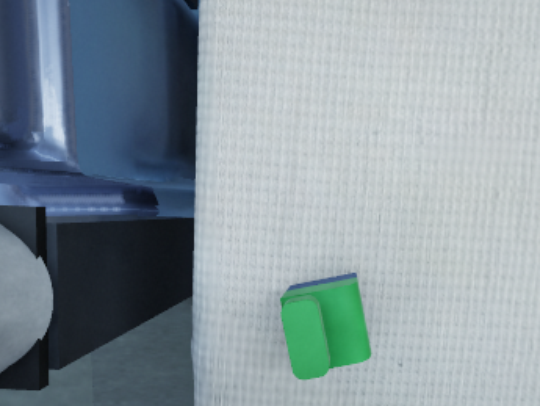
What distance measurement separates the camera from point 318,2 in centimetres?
45.7

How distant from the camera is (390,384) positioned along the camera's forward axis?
0.44m

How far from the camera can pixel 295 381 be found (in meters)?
0.46

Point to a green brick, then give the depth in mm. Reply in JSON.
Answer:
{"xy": [329, 337], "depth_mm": 379}

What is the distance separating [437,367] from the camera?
43.7cm

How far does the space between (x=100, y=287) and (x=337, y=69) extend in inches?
13.74

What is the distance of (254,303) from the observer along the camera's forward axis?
459 millimetres

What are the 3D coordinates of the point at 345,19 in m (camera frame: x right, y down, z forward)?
(0.069, -0.161, 0.453)

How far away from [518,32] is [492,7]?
0.03 meters

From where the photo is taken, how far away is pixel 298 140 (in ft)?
1.50

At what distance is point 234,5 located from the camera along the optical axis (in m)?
0.47

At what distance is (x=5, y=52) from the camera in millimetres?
505

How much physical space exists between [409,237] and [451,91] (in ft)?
0.45

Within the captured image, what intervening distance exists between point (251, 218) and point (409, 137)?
0.16 metres

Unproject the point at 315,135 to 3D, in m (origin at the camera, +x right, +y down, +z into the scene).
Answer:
(0.043, -0.060, 0.456)
